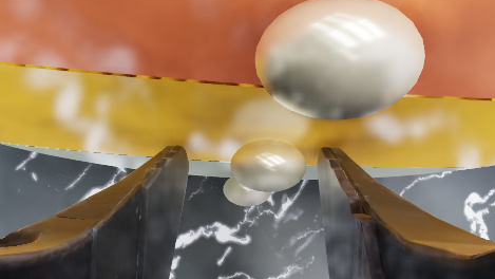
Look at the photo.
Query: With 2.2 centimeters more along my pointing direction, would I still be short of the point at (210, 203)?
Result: yep
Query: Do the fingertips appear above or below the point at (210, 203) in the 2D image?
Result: In the 2D image, the fingertips are above the point at (210, 203).
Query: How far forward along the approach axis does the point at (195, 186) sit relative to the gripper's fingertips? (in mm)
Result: Roughly 46 millimeters.
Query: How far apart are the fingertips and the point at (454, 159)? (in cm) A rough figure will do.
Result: 8 centimeters away.
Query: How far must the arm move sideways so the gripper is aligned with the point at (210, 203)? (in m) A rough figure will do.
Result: For the point at (210, 203): 0.03 meters left.
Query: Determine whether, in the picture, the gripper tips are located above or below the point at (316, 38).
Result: In the picture, the gripper tips are below the point at (316, 38).
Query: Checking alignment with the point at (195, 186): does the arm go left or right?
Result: That's left.
